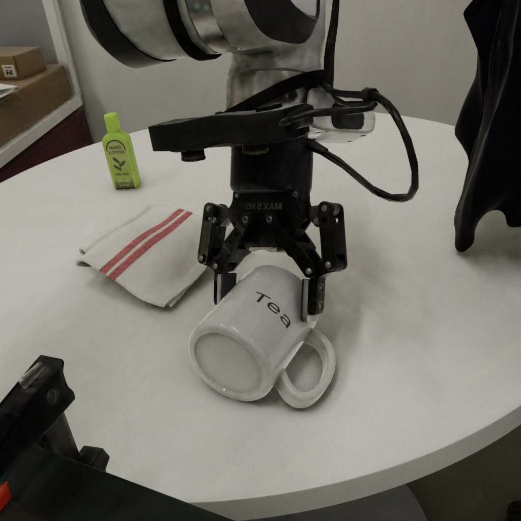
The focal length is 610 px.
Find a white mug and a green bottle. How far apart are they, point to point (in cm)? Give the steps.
White mug: at (243, 325), depth ≈ 49.0 cm
Green bottle: at (117, 160), depth ≈ 92.2 cm
Gap in the image plane ≈ 28.7 cm
Depth gap = 92.2 - 49.0 = 43.2 cm
Total distance = sqrt(gap in the image plane^2 + depth gap^2) = sqrt(28.7^2 + 43.2^2) = 51.9 cm
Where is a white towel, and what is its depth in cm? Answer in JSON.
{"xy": [169, 257], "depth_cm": 70.1}
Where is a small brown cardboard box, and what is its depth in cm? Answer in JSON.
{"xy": [25, 61], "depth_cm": 132.2}
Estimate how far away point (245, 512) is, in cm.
45.3
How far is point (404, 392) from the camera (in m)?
0.520
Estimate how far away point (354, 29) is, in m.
1.340
